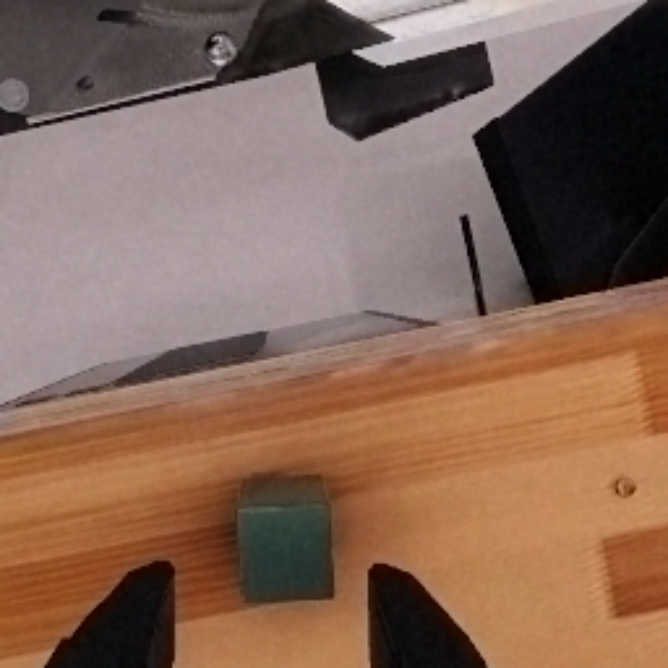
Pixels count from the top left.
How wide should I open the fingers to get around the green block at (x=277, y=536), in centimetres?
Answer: 2.8 cm
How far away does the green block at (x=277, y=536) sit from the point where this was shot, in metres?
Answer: 0.177 m
